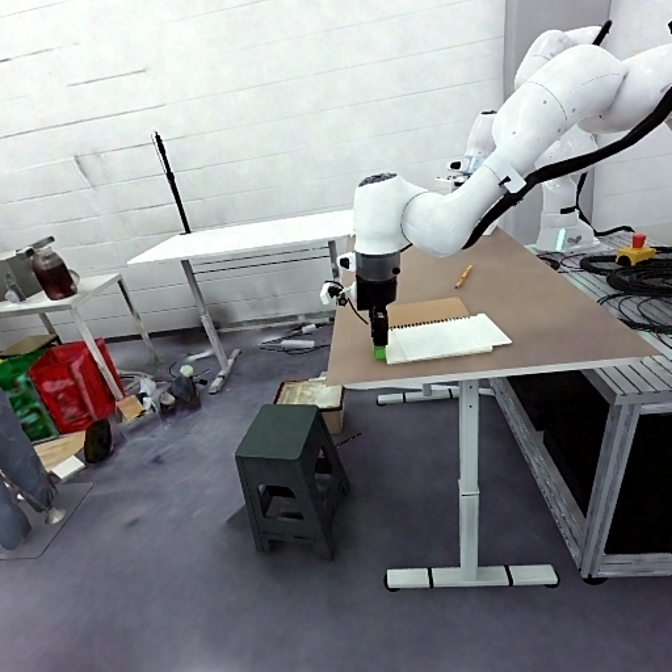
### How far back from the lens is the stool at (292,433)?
The camera is 130.4 centimetres from the stool at (292,433).

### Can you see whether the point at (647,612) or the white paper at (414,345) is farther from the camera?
The point at (647,612) lies farther out.

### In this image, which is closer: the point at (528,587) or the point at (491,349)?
That's the point at (491,349).

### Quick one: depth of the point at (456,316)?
Maybe 91.1 centimetres.

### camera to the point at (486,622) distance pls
I'd say 113.6 centimetres.

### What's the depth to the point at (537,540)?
That's 132.2 centimetres.

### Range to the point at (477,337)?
Depth: 80.2 centimetres.

